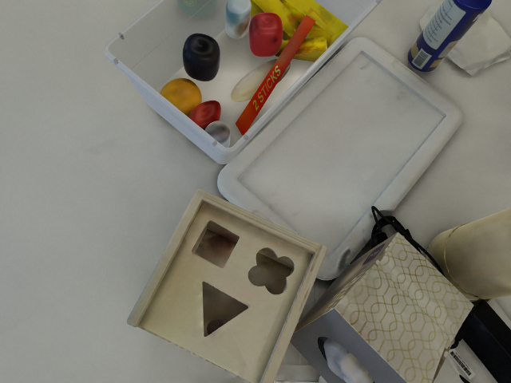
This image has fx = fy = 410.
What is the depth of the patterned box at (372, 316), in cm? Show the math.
Actual size ≈ 14.3 cm
Edges: (335, 280), (435, 377)
Size in pixels = √((435 − 335)² + (377 − 280)²) = 139 px
Depth = focal length × actual size ÷ size in pixels = 410 × 14.3 ÷ 139 = 42.2 cm
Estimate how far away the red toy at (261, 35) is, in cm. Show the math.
Actual size ≈ 4.7 cm
Edges: (249, 35), (282, 35)
Size in pixels = 282 − 249 = 33 px
Depth = focal length × actual size ÷ size in pixels = 410 × 4.7 ÷ 33 = 58.4 cm
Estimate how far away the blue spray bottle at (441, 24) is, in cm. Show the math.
Actual size ≈ 5.0 cm
Edges: (432, 16), (459, 40)
Size in pixels = √((459 − 432)² + (40 − 16)²) = 36 px
Depth = focal length × actual size ÷ size in pixels = 410 × 5.0 ÷ 36 = 56.9 cm
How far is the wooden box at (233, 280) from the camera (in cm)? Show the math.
Actual size ≈ 13.8 cm
Edges: (197, 356), (263, 218)
Size in pixels = √((263 − 197)² + (356 − 218)²) = 153 px
Depth = focal length × actual size ÷ size in pixels = 410 × 13.8 ÷ 153 = 37.0 cm
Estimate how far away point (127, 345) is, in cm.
48.1
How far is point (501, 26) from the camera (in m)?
0.67
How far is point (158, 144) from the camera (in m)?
0.56
